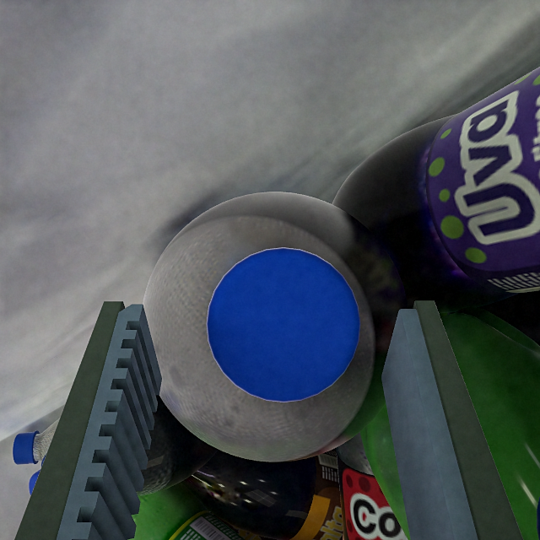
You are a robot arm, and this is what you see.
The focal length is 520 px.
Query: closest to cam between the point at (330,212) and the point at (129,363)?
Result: the point at (129,363)
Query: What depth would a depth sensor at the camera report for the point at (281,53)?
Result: 10.3 cm
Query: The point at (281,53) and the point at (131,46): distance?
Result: 3.9 cm
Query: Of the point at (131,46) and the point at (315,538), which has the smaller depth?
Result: the point at (131,46)
